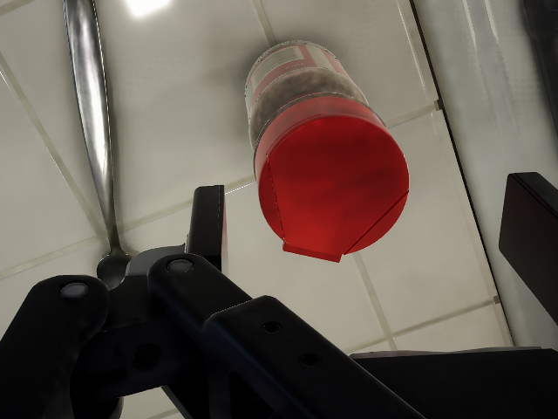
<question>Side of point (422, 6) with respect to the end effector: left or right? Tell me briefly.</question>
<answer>My answer: right.</answer>
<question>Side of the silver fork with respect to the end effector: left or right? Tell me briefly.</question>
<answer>My answer: left.</answer>
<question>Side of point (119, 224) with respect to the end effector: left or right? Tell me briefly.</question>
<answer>My answer: left.</answer>
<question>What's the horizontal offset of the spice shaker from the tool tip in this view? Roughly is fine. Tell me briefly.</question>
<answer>Just about 1 cm left.</answer>
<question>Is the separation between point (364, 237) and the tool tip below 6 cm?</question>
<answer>Yep</answer>
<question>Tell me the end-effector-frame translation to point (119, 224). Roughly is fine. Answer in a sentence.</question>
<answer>It's 9 cm left, 7 cm down and 13 cm forward.</answer>
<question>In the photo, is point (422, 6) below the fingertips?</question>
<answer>Nope.</answer>
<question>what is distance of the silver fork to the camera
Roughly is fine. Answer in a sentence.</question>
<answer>I'd estimate 30 cm.</answer>
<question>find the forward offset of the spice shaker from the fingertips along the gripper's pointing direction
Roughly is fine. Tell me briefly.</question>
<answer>Estimated 2 cm.</answer>
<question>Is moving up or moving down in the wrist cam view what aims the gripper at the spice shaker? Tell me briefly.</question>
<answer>Up, toward the spice shaker.</answer>
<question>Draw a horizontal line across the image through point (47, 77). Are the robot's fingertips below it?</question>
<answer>Yep.</answer>
